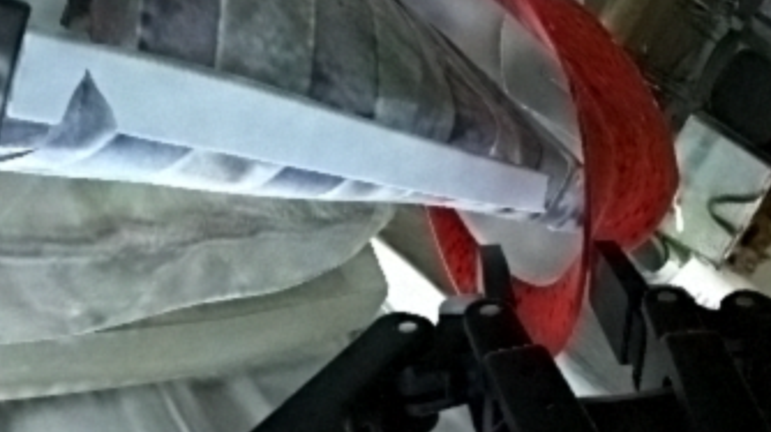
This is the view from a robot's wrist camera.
Question: Find the left/right offset of the surface at <608, 218> relative to the tips of the gripper. Measure in mm.
Answer: The off-center distance of the surface at <608, 218> from the gripper centerline is 30 mm to the right.

Question: What's the approach-axis offset to the surface at <608, 218> from the fingertips in mm?
Answer: For the fingertips to be even with the surface at <608, 218>, the arm must advance 36 mm.

